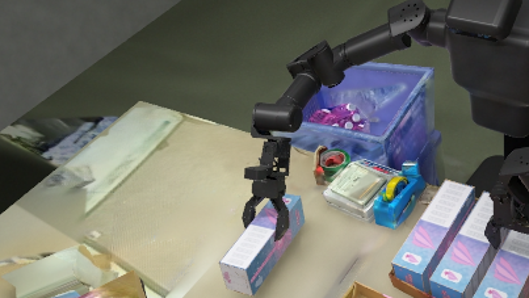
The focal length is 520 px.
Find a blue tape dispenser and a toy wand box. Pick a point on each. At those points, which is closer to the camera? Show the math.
Blue tape dispenser: at (401, 189), depth ≈ 151.2 cm
Toy wand box: at (238, 263), depth ≈ 135.1 cm
Comparison: 135.1 < 151.2
Closer to the camera: toy wand box
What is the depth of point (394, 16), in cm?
139.8
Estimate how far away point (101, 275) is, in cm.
168.2
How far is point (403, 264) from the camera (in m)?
1.30
